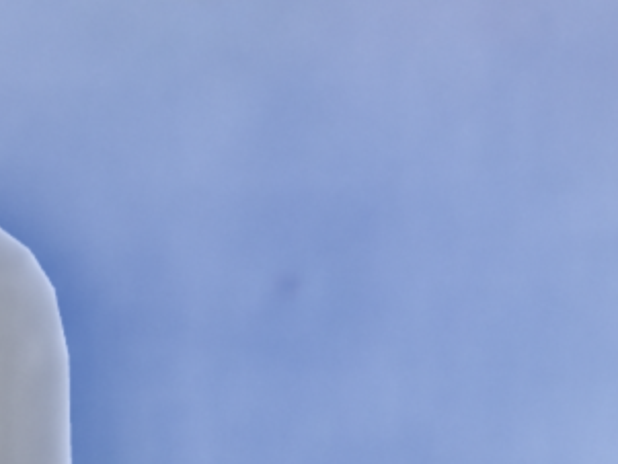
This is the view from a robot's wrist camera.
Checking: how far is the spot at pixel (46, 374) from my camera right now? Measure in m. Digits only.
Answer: 0.209
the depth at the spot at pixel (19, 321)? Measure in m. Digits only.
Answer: 0.205
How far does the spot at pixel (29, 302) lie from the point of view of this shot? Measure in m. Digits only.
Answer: 0.208
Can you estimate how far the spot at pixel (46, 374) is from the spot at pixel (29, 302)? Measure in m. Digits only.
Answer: 0.011
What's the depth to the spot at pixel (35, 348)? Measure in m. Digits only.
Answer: 0.207
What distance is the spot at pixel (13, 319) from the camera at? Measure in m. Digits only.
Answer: 0.204
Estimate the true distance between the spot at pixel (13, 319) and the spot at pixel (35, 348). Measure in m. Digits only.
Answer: 0.006
